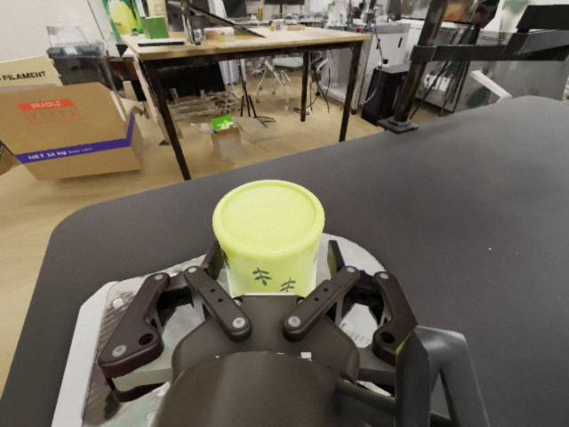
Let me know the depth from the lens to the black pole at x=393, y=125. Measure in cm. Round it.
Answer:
56 centimeters
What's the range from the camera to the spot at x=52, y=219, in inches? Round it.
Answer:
54 inches
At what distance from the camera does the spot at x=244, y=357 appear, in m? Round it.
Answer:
0.07 meters
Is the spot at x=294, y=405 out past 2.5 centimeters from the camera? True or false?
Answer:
True
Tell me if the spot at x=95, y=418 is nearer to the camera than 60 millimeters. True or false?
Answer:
False
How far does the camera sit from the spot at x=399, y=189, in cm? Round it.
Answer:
38 centimeters
